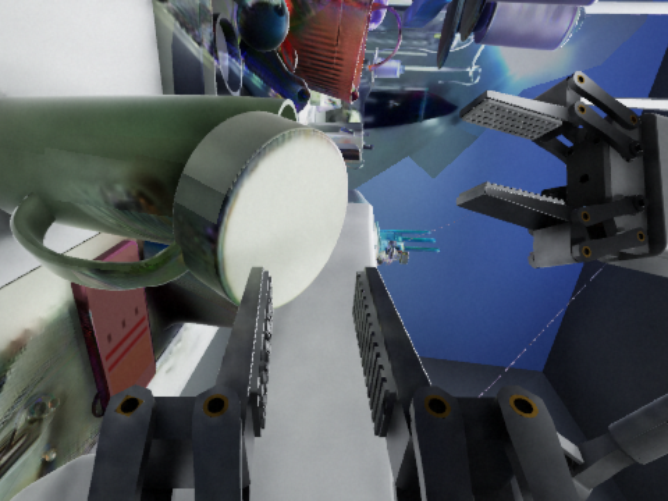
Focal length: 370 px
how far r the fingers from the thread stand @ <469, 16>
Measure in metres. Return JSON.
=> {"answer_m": 0.357}
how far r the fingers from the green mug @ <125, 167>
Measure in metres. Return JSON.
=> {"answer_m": 0.113}
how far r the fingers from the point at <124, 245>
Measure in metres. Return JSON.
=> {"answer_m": 0.248}
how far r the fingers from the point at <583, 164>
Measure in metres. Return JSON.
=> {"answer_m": 0.210}
